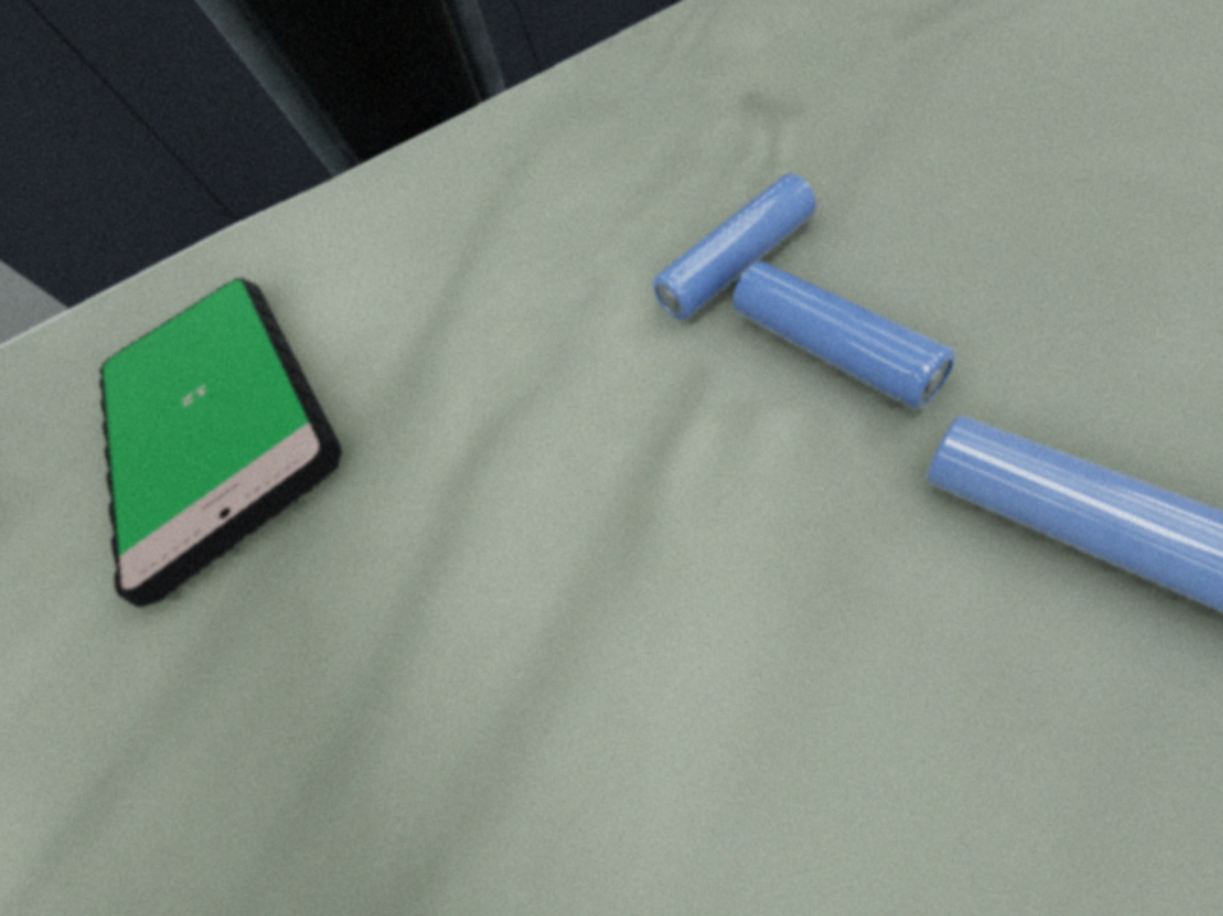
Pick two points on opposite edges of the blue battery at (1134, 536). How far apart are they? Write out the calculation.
Physical size ≈ 1.7 cm
Endpoints: (1123, 567), (1154, 485)
Size in pixels = √((1154 - 1123)² + (567 - 485)²) = 88 px
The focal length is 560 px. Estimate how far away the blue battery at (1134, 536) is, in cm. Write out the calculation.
Distance from the camera = focal length · physical size / size in pixels = 560 · 1.7 / 88 = 10.8 cm
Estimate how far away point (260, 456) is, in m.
0.195
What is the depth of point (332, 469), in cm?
19.1
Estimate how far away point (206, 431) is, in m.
0.211
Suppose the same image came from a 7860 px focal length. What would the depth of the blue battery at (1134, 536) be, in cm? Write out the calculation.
Distance from the camera = focal length · physical size / size in pixels = 7860 · 1.7 / 88 = 151.8 cm
